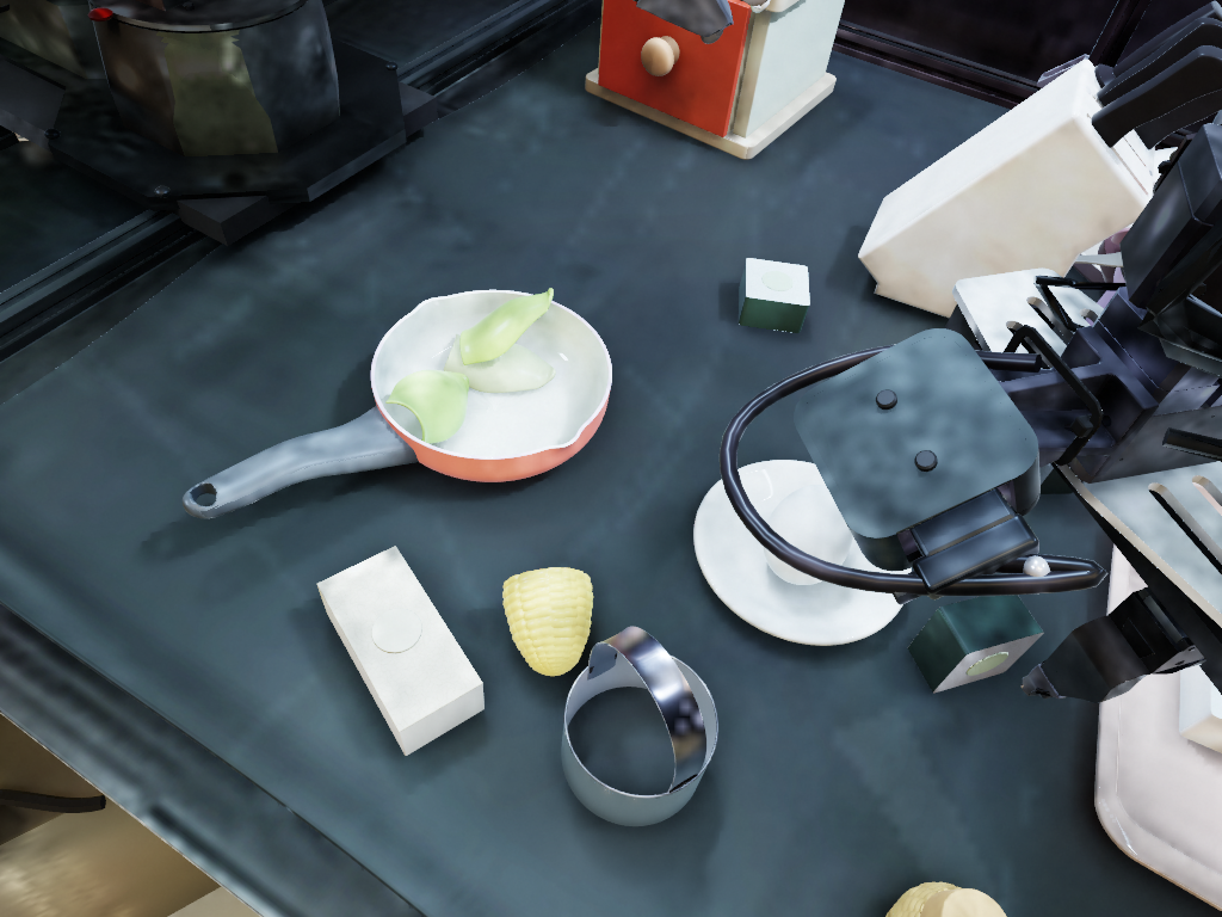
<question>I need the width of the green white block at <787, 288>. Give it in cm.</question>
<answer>roughly 4.4 centimetres</answer>
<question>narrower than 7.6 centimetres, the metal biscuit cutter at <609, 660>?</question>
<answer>yes</answer>
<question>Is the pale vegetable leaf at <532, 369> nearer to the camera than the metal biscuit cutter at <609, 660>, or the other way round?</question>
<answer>the metal biscuit cutter</answer>
